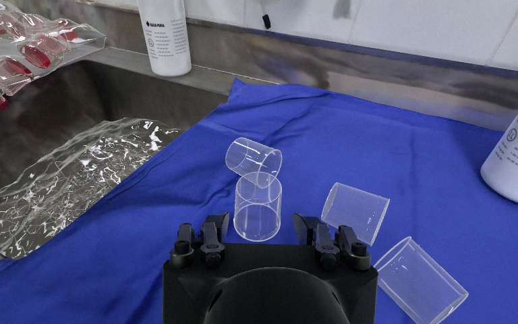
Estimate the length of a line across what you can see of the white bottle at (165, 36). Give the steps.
True size ~ 8.5 cm
Edges: (145, 39), (187, 34)
Size in the image = sqrt((187 - 145)**2 + (39 - 34)**2) = 42 px
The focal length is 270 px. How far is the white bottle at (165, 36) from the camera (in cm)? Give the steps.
Depth = focal length * true size / size in the image = 270 * 8.5 / 42 = 54.6 cm
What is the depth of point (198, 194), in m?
0.312
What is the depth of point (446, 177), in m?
0.352
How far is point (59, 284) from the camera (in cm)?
22.6
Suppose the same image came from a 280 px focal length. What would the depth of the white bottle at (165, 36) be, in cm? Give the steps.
Depth = focal length * true size / size in the image = 280 * 8.5 / 42 = 56.7 cm
